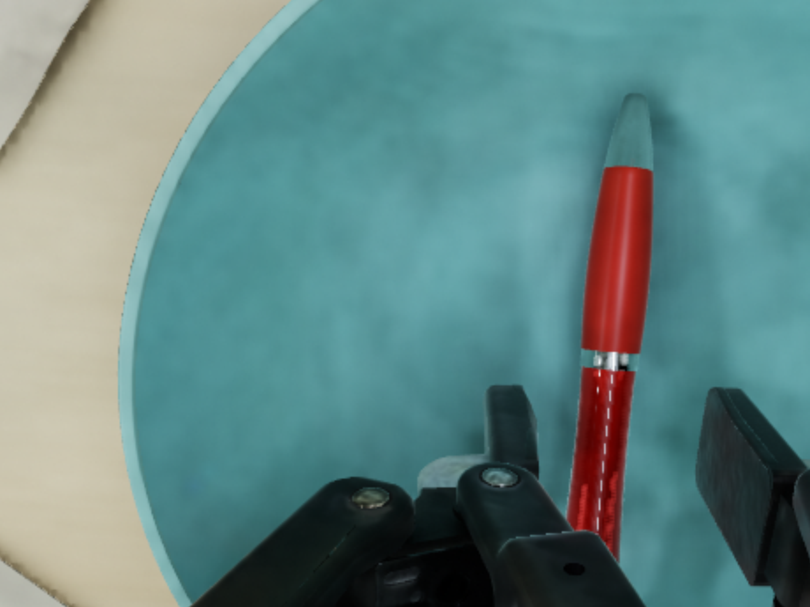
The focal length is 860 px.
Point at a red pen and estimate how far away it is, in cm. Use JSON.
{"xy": [624, 197], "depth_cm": 17.0}
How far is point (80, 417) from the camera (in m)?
0.212
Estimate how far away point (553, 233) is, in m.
0.189
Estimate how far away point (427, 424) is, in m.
0.206
